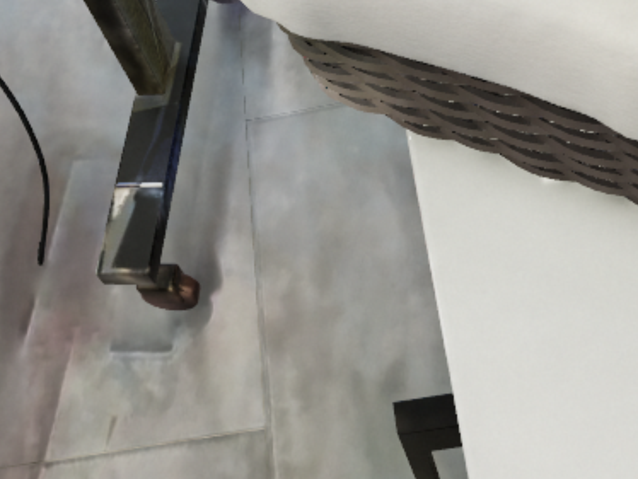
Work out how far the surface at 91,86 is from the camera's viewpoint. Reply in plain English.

Roughly 4.8 feet from the viewpoint.

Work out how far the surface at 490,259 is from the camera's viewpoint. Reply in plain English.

Roughly 0.8 feet from the viewpoint.

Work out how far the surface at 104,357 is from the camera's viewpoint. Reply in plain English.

Roughly 4.1 feet from the viewpoint.

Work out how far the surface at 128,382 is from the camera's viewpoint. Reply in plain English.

Roughly 4.0 feet from the viewpoint.

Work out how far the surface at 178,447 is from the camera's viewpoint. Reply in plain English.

Roughly 3.8 feet from the viewpoint.

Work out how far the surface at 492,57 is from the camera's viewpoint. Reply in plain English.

Roughly 0.7 feet from the viewpoint.

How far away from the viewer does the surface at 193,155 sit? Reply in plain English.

The surface at 193,155 sits about 4.5 feet away.

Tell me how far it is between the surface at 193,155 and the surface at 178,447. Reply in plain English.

Roughly 1.4 feet.

